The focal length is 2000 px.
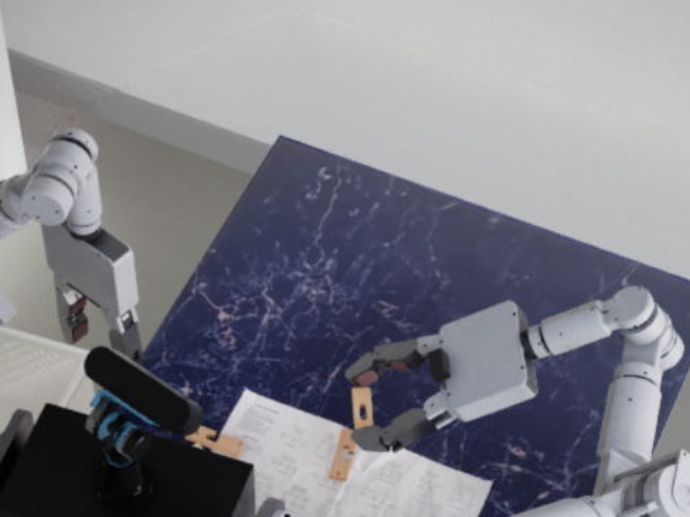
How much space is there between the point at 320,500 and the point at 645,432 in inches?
21.81

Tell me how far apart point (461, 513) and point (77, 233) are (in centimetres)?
73.7

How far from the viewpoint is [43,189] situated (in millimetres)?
2623

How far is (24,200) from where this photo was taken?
8.662ft

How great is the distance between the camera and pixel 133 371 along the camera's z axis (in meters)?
2.352

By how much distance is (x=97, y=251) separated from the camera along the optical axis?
9.228 ft

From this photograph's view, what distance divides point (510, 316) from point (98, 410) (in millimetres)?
783

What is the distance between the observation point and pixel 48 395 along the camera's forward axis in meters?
3.476

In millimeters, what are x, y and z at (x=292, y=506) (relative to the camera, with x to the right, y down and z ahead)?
(-80, 379, 3046)

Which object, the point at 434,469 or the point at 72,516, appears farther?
the point at 434,469

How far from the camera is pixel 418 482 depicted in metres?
3.079

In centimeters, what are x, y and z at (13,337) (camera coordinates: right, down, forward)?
(-56.3, 13.5, 337.6)

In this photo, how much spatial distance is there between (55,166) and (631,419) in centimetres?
85.8

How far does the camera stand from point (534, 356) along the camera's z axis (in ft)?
9.476

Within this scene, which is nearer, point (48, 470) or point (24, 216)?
point (48, 470)

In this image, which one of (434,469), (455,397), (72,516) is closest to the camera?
(72,516)

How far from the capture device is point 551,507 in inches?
100.11

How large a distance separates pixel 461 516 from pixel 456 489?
0.048m

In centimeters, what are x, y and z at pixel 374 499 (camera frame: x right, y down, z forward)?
(4.6, 36.9, 305.8)

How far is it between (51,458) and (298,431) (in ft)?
2.345

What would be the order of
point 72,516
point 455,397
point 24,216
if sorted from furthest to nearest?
1. point 455,397
2. point 24,216
3. point 72,516

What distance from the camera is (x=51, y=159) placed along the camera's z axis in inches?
104.48
